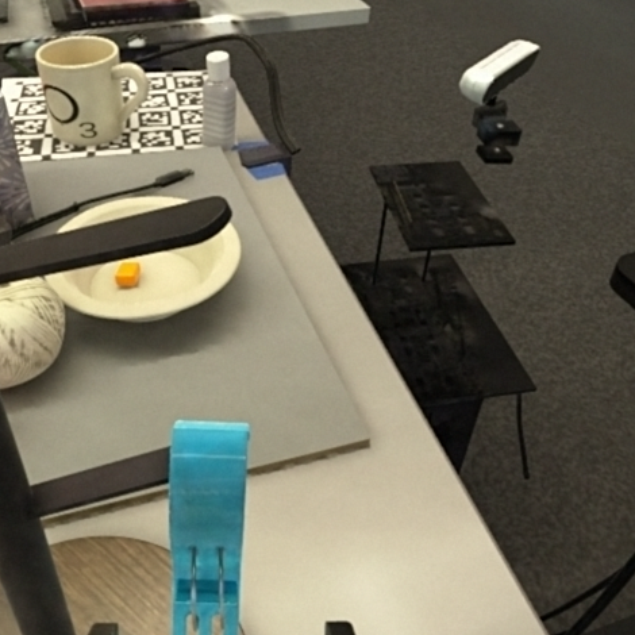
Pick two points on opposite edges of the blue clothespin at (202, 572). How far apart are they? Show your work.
Physical size: about 2.2 cm
Edge pixels: (173, 571), (240, 575)
Size in the image = sqrt((240 - 173)^2 + (575 - 571)^2) = 67 px
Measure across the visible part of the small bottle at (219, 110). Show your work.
Physical size: about 7.1 cm
Edge pixels: (218, 145), (220, 81)
Size in the image = sqrt((220 - 218)^2 + (145 - 81)^2) = 64 px
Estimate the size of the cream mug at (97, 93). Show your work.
Physical size: about 12.2 cm
Edge pixels: (84, 36), (108, 141)
Size in the image = sqrt((108 - 84)^2 + (141 - 36)^2) = 108 px
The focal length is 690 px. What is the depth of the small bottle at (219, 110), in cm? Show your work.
Distance from the camera = focal length * physical size / size in the image = 690 * 7.1 / 64 = 76.5 cm
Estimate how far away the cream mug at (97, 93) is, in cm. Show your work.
Distance from the camera = focal length * physical size / size in the image = 690 * 12.2 / 108 = 77.9 cm
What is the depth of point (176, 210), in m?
0.131
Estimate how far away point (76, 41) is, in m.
0.774
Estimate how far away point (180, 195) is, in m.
0.681
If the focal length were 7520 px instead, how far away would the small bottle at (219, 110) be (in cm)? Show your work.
Distance from the camera = focal length * physical size / size in the image = 7520 * 7.1 / 64 = 834.2 cm
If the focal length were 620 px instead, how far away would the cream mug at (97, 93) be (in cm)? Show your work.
Distance from the camera = focal length * physical size / size in the image = 620 * 12.2 / 108 = 70.0 cm
